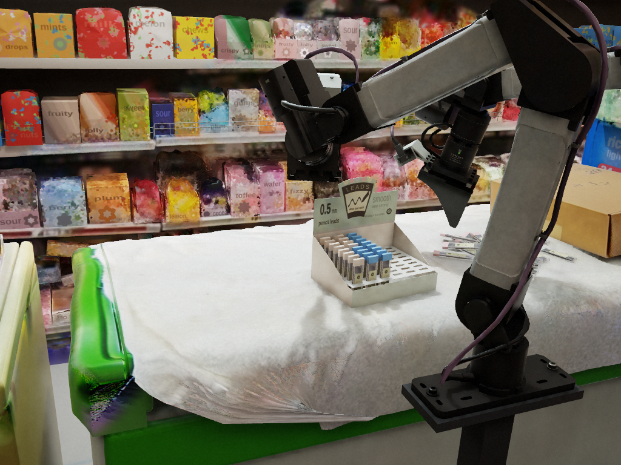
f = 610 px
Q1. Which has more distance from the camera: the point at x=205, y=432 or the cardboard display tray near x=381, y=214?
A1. The cardboard display tray near x=381, y=214.

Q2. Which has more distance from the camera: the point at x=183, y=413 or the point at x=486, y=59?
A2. The point at x=183, y=413.

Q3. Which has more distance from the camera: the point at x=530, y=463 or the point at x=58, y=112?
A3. The point at x=58, y=112.

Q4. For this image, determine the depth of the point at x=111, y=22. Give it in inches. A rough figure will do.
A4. Approx. 80 in.

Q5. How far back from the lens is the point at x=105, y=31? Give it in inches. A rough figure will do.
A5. Approx. 80 in.

